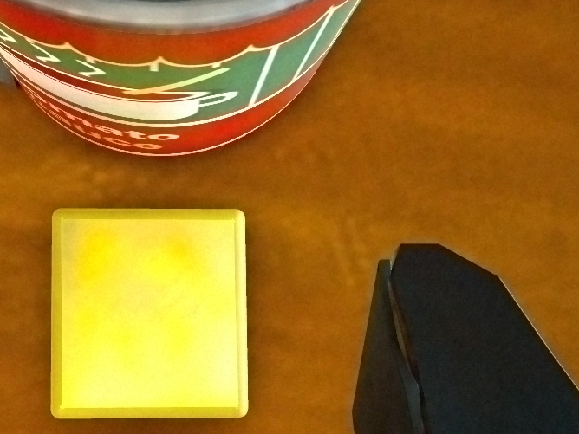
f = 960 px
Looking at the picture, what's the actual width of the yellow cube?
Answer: Approximately 29 mm
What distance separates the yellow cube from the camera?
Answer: Approximately 142 mm
